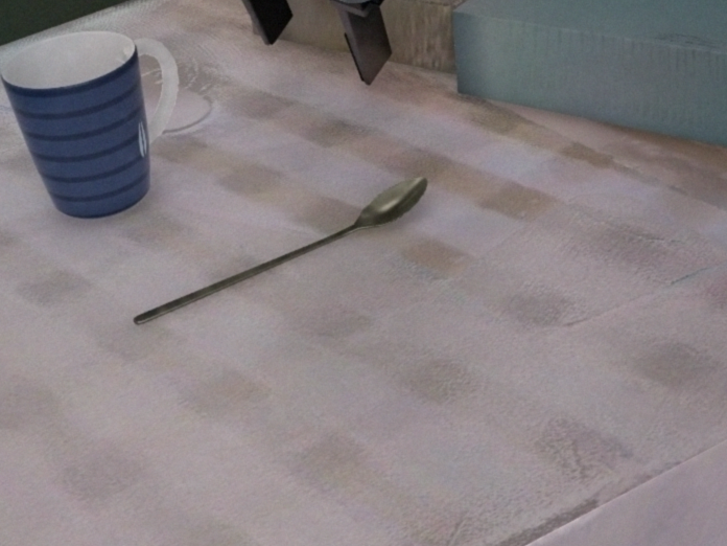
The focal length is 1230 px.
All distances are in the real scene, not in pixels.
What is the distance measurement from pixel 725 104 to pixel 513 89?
0.453 feet

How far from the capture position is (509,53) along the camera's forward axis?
77.2 centimetres

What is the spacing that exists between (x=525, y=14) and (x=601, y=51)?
0.192 feet

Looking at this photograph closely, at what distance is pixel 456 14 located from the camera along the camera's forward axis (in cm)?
77.9

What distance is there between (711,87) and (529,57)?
117 millimetres

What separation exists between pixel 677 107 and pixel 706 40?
4.1cm

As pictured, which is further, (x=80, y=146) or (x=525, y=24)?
(x=525, y=24)

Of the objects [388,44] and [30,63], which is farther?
[388,44]

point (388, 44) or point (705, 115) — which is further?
point (388, 44)

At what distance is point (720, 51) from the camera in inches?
27.14

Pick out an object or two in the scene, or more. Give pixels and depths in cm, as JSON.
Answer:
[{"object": "spoon", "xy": [411, 188], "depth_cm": 69.7}, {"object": "blue mug", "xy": [62, 115], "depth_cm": 67.4}]

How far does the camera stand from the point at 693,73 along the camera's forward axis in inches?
27.74

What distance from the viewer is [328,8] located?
873 mm

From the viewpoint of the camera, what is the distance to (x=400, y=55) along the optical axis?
0.855 metres

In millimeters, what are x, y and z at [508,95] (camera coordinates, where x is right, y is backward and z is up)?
(92, -789, 113)

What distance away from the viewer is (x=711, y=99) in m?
0.706

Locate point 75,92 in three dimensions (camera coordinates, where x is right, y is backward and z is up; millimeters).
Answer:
(-158, -667, 99)

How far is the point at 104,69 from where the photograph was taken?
737 mm
